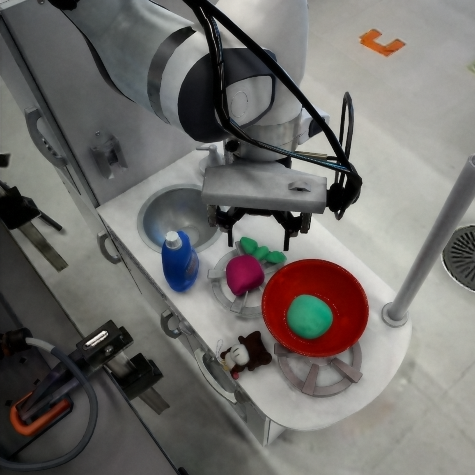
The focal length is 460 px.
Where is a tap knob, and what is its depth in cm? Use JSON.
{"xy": [213, 154], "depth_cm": 85.8}
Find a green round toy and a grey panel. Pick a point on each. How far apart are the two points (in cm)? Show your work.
Green round toy: at (305, 315), depth ≈ 66.3 cm
Grey panel: at (10, 73), depth ≈ 69.3 cm
Difference across the image ≈ 57.4 cm
Depth difference = 69.3 - 66.3 = 3.0 cm
Total distance = sqrt(difference across the image^2 + depth difference^2) = sqrt(57.4^2 + 3.0^2) = 57.5 cm
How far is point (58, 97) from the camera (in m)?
0.659
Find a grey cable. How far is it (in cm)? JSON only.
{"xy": [47, 464], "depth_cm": 32.3}
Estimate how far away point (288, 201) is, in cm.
48.9
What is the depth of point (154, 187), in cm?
88.7
